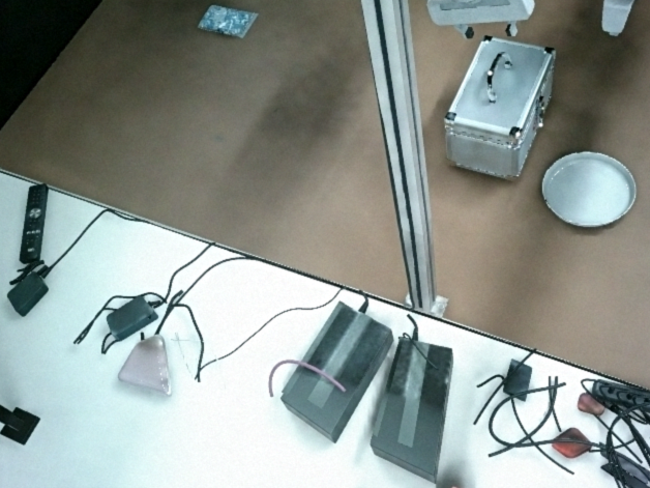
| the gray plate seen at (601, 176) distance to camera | 5ft |
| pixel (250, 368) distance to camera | 5ft |
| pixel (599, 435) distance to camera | 4ft |
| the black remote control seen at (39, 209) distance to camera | 6ft |
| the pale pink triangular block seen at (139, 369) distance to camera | 5ft |
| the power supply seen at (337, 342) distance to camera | 5ft |
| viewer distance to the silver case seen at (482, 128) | 5ft |
